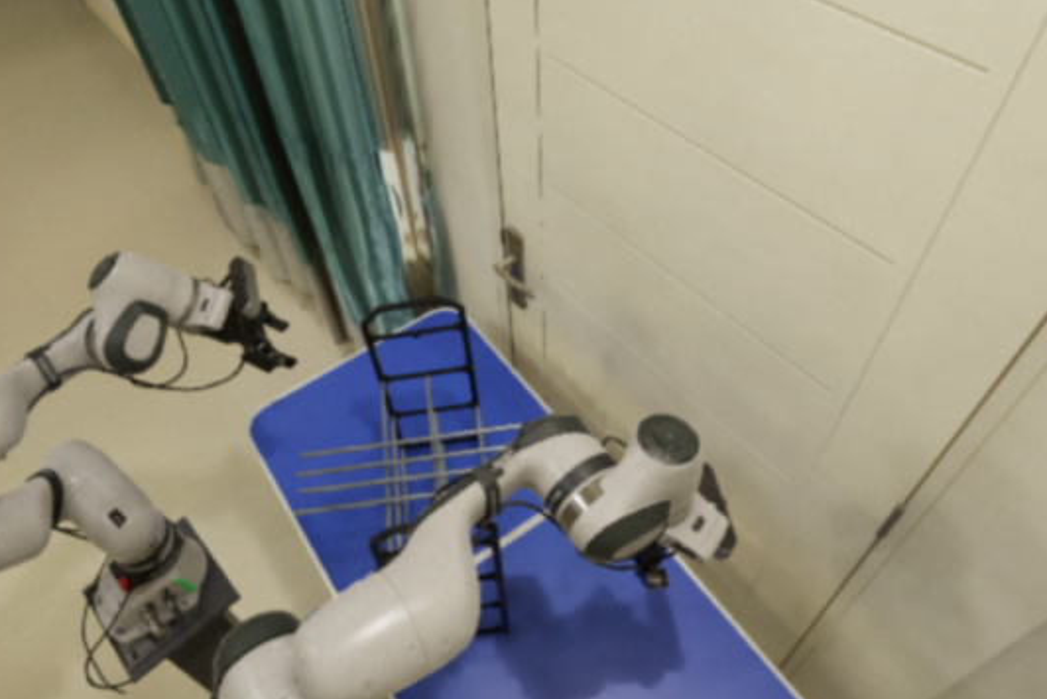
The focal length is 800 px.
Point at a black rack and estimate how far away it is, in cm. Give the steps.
Pixel: (418, 333)
Edge pixels: (376, 374), (471, 360)
Apparent span = √((471 − 376)² + (374 − 360)²) = 96 px
Real span ≈ 18.3 cm
Depth = focal length × real span ÷ apparent span = 800 × 18.3 ÷ 96 = 152.5 cm
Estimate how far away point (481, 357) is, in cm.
189.3
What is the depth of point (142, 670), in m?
1.52
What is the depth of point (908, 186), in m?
0.87
